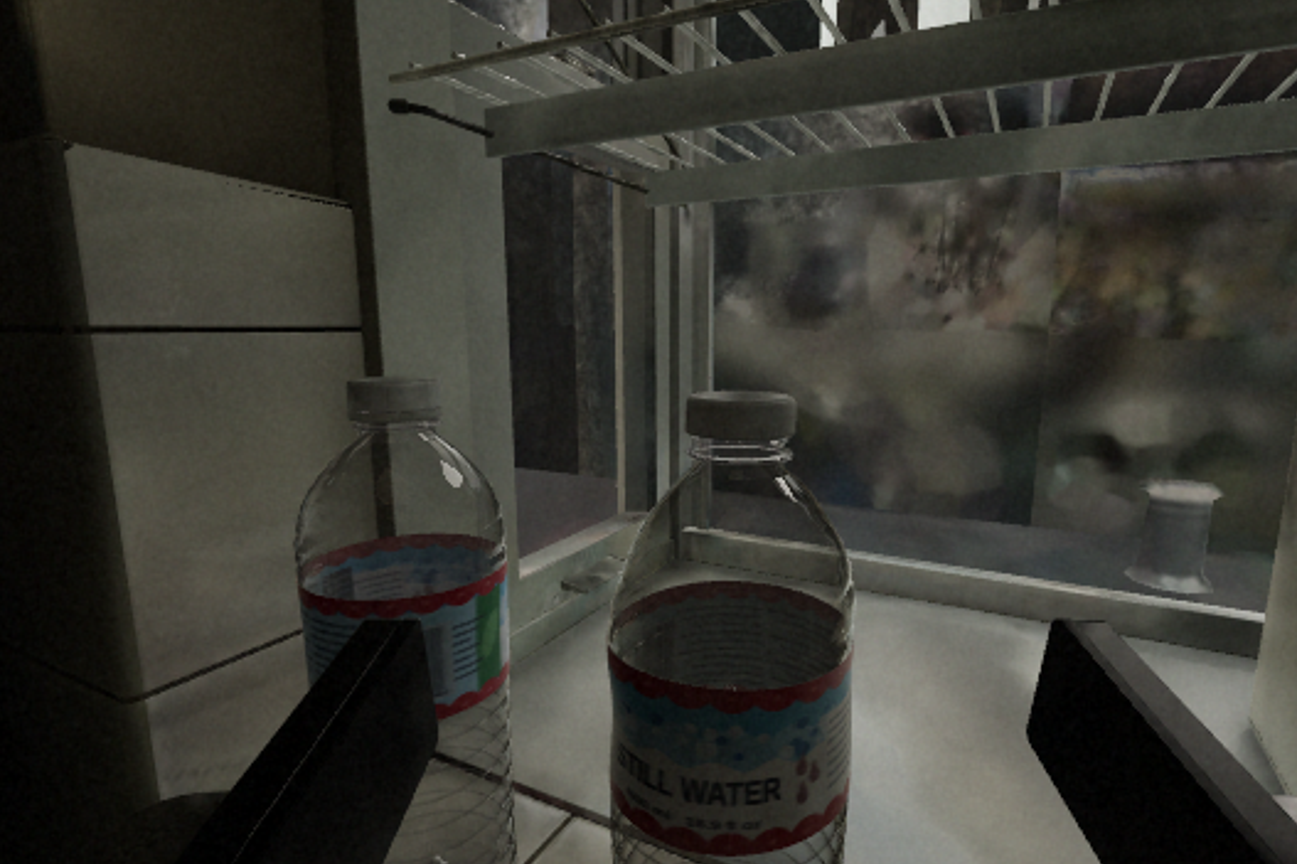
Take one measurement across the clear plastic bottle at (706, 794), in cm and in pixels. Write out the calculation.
Real size ≈ 6.0 cm
Edge pixels: (610, 792), (848, 799)
Apparent size = √((848 − 610)² + (799 − 792)²) = 238 px
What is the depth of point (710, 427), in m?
0.160
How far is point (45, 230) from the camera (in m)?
0.219
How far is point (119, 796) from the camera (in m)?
0.261
